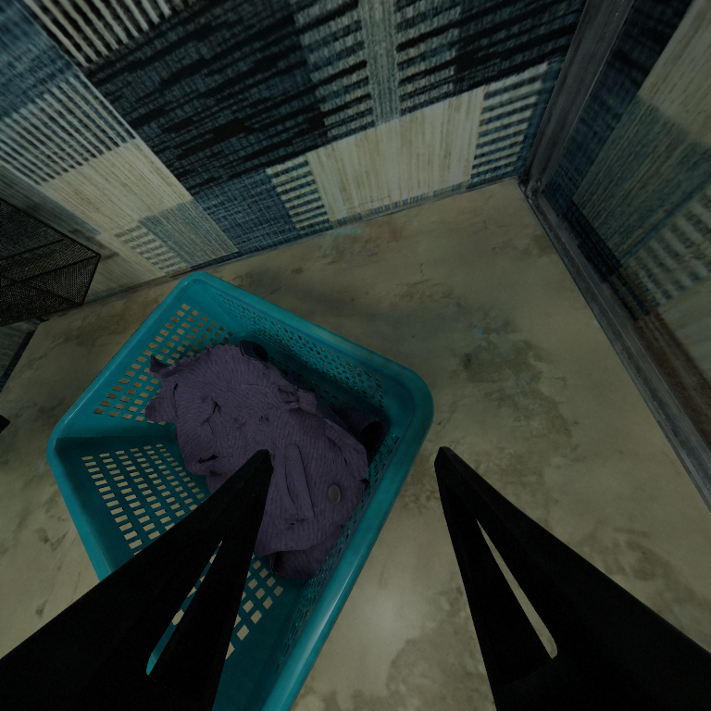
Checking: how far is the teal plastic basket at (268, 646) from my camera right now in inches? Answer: 6.7
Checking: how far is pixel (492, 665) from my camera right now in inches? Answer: 2.5
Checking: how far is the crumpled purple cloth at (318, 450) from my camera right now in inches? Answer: 8.7
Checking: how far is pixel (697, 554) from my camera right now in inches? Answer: 6.7
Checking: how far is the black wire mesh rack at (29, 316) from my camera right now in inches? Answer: 16.3
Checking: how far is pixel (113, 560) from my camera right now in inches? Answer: 7.0
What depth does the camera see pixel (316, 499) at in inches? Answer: 8.3
